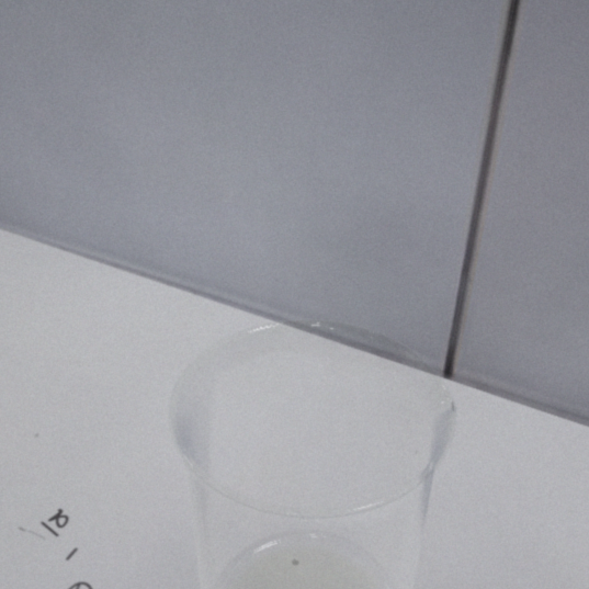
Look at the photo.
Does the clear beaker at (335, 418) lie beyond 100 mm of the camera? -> Yes
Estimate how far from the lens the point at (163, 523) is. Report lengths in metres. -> ~0.291 m
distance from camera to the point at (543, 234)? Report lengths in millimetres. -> ~310 mm
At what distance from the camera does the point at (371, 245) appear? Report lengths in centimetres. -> ~35.7 cm
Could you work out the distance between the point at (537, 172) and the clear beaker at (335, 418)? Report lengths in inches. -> ~5.5 in
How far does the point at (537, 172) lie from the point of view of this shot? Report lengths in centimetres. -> ~29.7 cm
